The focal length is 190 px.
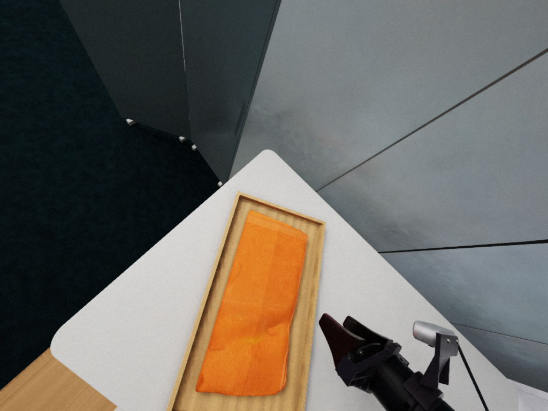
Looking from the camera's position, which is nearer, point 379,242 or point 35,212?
point 379,242

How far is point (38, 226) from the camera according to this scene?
88.1 cm

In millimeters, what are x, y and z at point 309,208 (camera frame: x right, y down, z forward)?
(105, 9, 557)

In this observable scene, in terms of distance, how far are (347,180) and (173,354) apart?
638mm

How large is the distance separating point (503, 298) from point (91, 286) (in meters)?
1.60

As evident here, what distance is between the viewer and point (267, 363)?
1.225 ft

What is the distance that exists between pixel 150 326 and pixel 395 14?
0.69 metres

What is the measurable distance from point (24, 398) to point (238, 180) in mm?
1216

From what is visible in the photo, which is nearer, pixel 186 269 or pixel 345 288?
pixel 186 269

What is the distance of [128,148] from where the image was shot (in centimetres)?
111.7

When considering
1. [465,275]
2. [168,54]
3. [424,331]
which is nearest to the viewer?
[424,331]

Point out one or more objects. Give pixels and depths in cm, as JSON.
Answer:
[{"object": "orange towel", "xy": [260, 279], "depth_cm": 41.5}, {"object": "wooden tray wall", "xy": [241, 195], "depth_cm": 46.7}]

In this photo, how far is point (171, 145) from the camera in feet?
3.98

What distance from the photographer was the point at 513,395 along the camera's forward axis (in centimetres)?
63.6

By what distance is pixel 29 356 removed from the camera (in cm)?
76.1

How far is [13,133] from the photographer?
94.5 centimetres

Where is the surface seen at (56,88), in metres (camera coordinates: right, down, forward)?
(-1.239, -0.669, 1.073)

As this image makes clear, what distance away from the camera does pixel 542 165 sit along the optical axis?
0.35 metres
